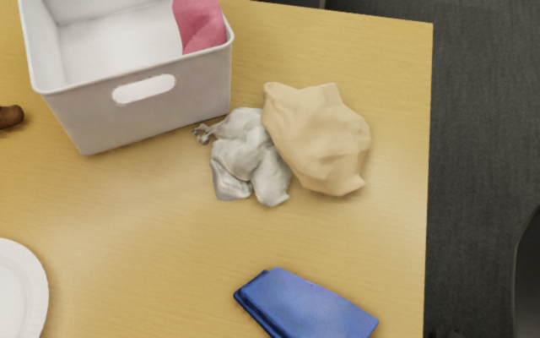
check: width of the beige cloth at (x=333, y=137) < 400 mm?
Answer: Yes
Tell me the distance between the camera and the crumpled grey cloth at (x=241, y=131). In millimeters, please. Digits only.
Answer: 715
